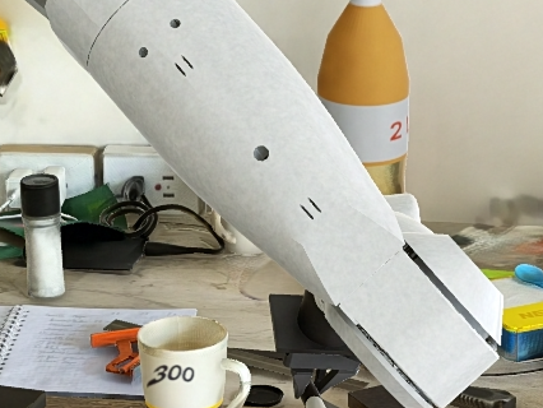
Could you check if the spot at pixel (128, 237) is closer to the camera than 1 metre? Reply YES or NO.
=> NO.
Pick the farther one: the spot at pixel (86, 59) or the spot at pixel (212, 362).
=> The spot at pixel (212, 362).
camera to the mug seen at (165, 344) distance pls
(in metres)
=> ~2.34 metres.
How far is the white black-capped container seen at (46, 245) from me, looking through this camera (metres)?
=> ~2.70 metres.
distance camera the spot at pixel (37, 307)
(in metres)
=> ~2.66 metres.
